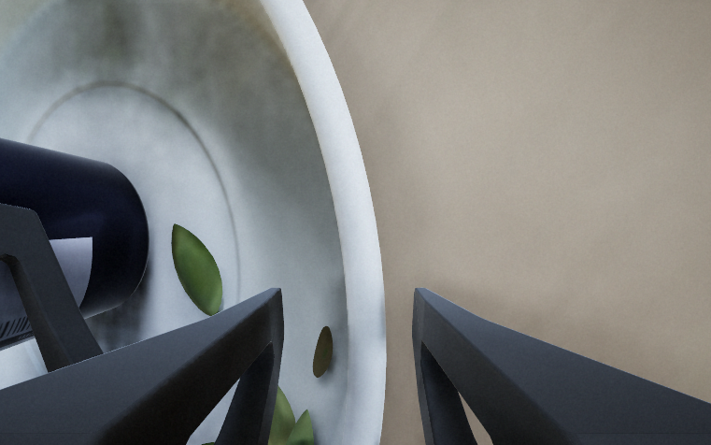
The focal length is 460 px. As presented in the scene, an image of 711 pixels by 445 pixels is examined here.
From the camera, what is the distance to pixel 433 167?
0.438 ft

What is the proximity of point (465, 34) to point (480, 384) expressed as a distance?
3.98 inches

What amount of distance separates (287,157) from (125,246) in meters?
0.07

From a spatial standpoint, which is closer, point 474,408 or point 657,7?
point 474,408

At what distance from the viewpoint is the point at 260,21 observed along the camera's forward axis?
0.14 m

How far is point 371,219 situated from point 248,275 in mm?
81

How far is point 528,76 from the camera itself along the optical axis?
121 mm

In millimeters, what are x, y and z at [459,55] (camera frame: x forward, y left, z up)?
(129, -29, 47)

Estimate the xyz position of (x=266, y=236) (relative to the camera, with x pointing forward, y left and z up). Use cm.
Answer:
(15.5, 3.0, -0.5)

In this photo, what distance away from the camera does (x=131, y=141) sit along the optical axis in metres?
0.18

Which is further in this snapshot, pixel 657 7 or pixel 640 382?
pixel 657 7

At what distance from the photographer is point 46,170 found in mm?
150

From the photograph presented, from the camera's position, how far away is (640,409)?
0.141ft

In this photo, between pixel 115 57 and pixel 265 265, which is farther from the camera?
pixel 115 57

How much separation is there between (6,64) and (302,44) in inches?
8.07

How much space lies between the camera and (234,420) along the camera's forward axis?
0.09 metres

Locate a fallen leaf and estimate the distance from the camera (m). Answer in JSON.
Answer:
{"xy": [195, 272], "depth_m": 0.169}

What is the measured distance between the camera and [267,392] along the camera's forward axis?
0.318 ft

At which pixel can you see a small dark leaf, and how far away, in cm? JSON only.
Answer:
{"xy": [326, 347], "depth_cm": 14.3}
